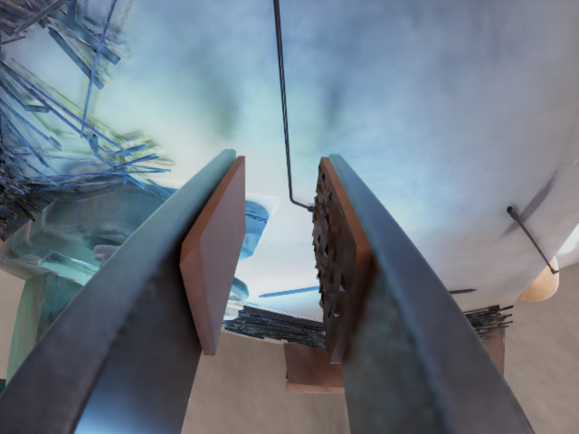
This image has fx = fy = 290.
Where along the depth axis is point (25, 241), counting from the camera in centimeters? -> approximately 11.6 cm
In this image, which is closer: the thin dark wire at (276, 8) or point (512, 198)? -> the thin dark wire at (276, 8)
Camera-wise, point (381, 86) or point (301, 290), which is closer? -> point (381, 86)
